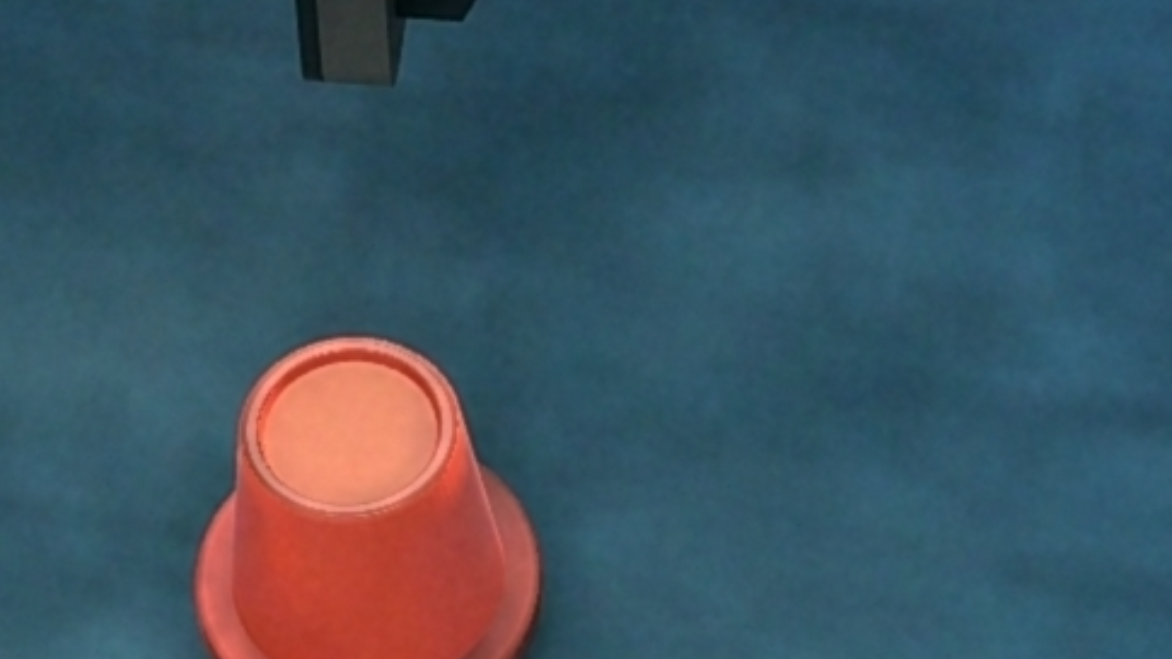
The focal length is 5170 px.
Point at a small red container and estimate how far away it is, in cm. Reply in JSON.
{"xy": [366, 474], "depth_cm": 46.9}
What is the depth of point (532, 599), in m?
0.491
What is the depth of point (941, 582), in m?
0.493
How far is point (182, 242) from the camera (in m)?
0.519
